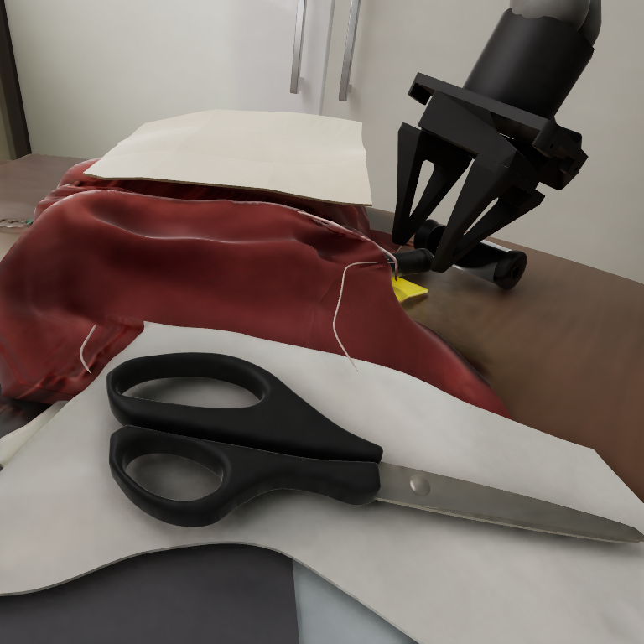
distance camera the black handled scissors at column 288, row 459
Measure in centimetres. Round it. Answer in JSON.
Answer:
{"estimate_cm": 11}
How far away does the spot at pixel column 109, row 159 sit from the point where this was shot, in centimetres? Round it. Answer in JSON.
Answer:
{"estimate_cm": 26}
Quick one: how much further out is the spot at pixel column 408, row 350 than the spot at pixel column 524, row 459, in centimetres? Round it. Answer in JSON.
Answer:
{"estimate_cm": 4}
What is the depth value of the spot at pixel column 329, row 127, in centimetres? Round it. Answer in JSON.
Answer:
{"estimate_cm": 36}
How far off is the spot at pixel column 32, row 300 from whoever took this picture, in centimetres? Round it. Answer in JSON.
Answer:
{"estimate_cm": 17}
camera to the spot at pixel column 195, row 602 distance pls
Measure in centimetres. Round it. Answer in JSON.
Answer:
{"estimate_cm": 10}
